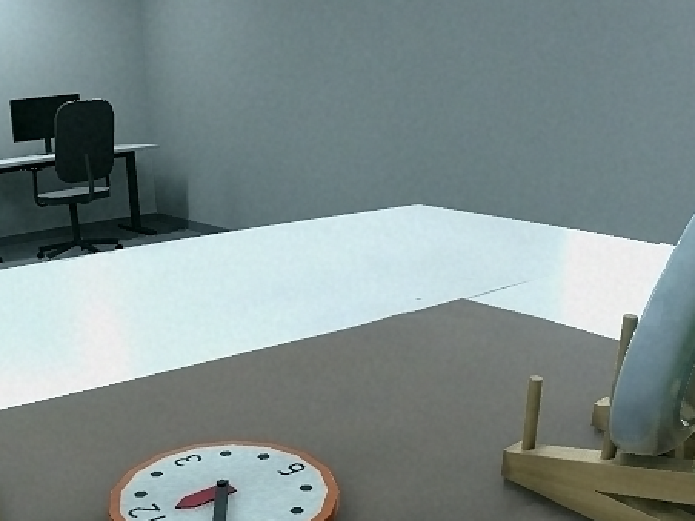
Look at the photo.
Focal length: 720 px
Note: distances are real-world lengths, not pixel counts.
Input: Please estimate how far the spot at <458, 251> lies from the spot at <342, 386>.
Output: 56.4 cm
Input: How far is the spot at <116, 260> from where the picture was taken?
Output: 108.7 cm
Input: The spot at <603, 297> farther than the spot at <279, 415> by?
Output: 30.4 cm
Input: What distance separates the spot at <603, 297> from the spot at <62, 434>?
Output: 62.2 cm
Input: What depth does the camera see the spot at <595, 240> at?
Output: 117.5 cm
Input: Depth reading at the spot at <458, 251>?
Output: 109.4 cm
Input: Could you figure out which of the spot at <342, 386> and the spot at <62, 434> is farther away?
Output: The spot at <342, 386>
